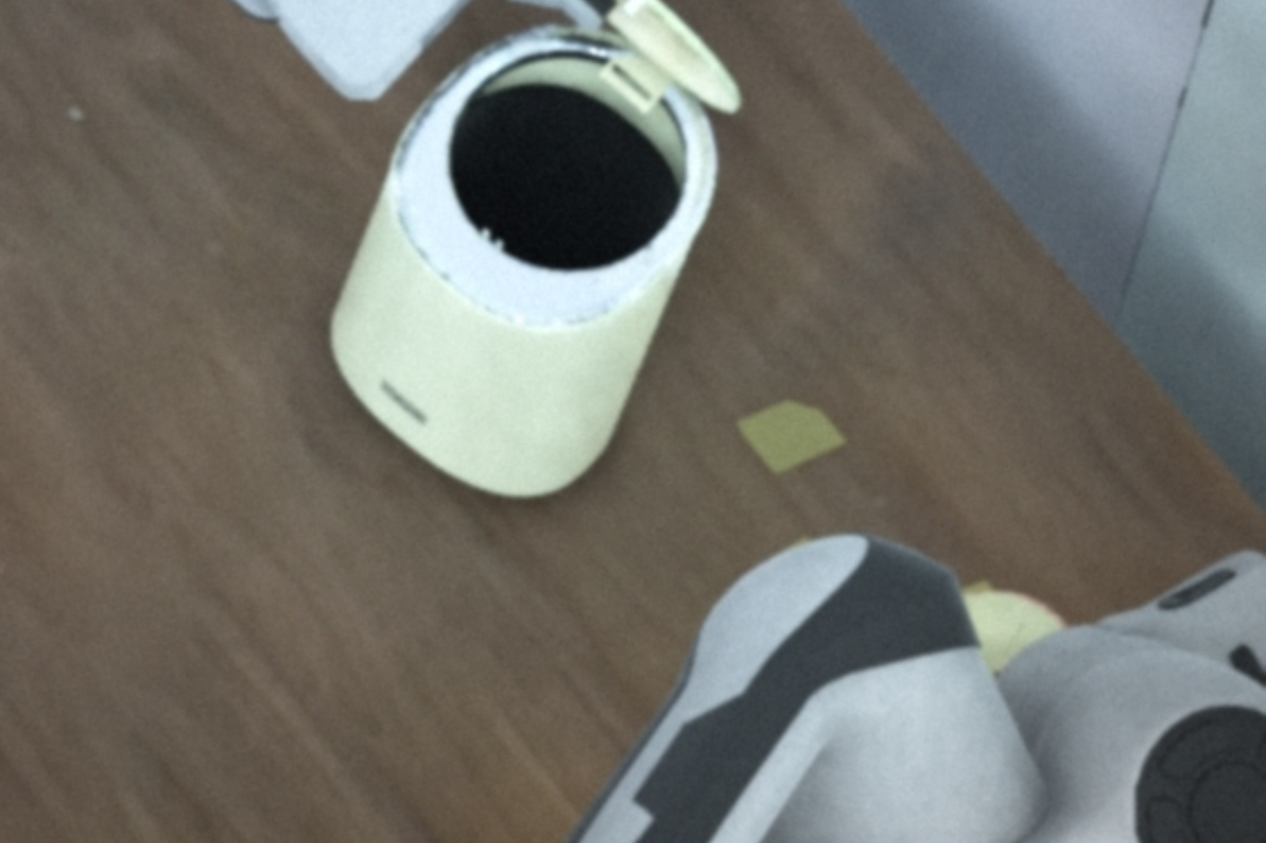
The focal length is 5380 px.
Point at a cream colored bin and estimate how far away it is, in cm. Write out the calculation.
Pixel: (557, 204)
Endpoints: (393, 158), (675, 278)
Apparent size = sqrt((675 - 393)^2 + (278 - 158)^2) = 306 px
Real size ≈ 12.3 cm
Depth = focal length * real size / apparent size = 5380 * 12.3 / 306 = 216.3 cm
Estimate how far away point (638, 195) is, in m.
2.210
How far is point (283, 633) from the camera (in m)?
2.261
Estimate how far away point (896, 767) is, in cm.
178.7
